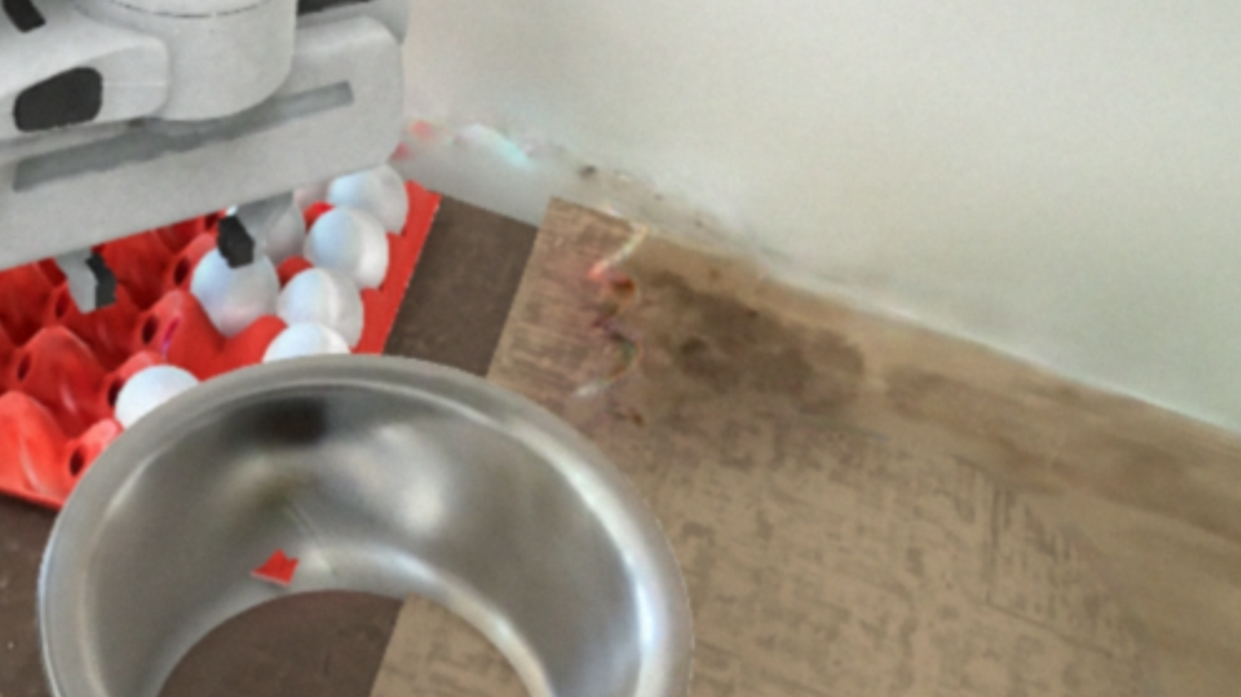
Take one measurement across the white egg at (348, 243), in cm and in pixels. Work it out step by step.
True size ≈ 4.4 cm
Edge pixels: (313, 225), (388, 265)
Size in pixels = sqrt((388 - 313)^2 + (265 - 225)^2) = 85 px
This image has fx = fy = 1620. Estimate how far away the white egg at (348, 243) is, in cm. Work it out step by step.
Distance from the camera = focal length * true size / size in pixels = 1620 * 4.4 / 85 = 83.9 cm
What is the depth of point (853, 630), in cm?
80.3
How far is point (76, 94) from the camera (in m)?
0.559
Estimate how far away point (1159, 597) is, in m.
0.865
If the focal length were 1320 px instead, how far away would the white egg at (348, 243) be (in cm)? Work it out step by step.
Distance from the camera = focal length * true size / size in pixels = 1320 * 4.4 / 85 = 68.3 cm
